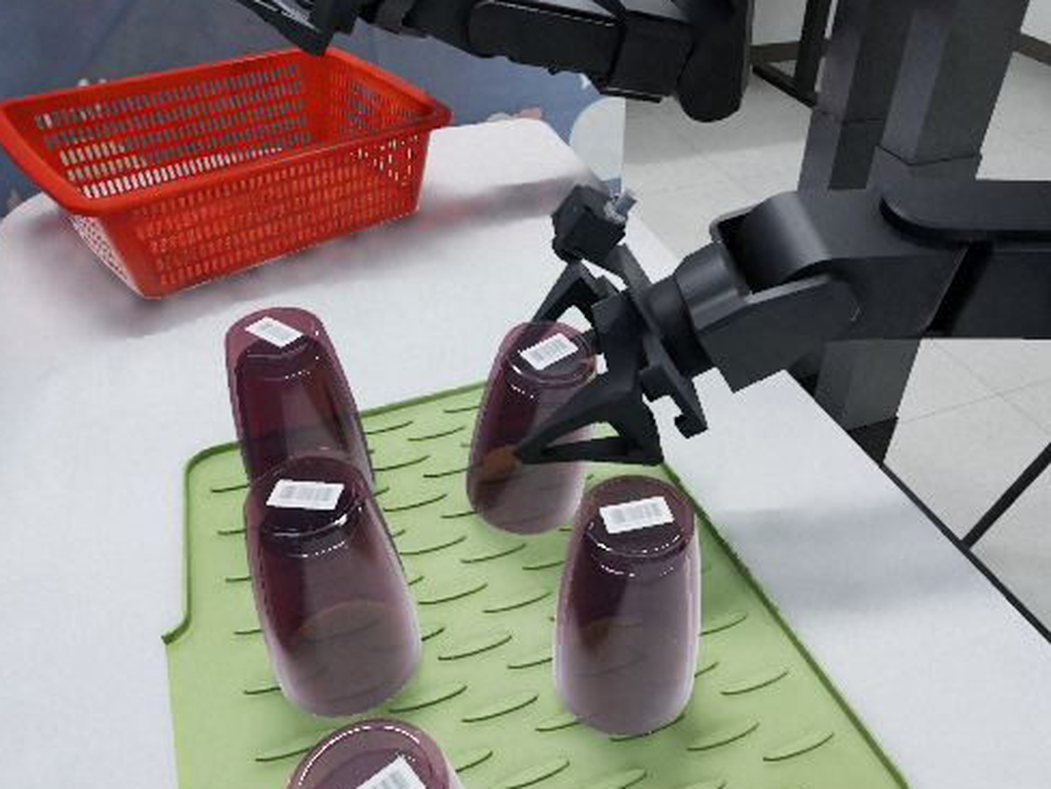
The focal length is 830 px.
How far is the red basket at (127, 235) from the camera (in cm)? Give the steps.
Real size ≈ 31.8 cm
Edge pixels: (56, 203), (429, 135)
Size in pixels = √((429 − 56)² + (203 − 135)²) = 379 px
Distance from the camera = focal length × real size ÷ size in pixels = 830 × 31.8 ÷ 379 = 69.6 cm
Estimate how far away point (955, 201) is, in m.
0.422
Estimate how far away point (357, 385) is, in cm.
64.0
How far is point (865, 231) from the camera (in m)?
0.418
